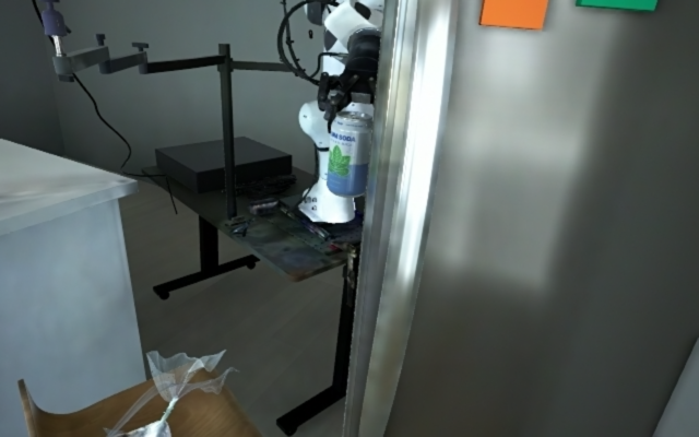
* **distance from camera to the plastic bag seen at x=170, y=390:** 76cm.
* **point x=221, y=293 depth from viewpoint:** 241cm.
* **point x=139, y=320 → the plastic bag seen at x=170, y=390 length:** 157cm.
